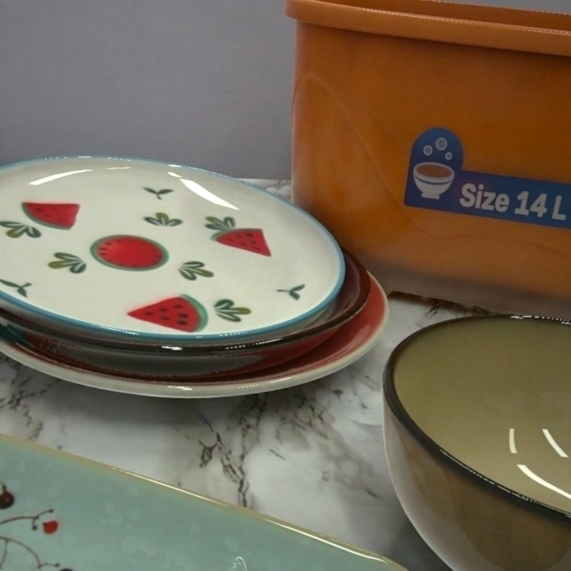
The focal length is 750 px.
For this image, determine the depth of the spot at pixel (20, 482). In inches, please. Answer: approx. 9 inches
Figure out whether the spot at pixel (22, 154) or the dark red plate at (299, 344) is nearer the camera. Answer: the dark red plate at (299, 344)
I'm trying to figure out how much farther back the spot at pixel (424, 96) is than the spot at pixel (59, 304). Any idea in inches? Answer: approx. 3 inches
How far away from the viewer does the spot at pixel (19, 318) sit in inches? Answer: approx. 12 inches
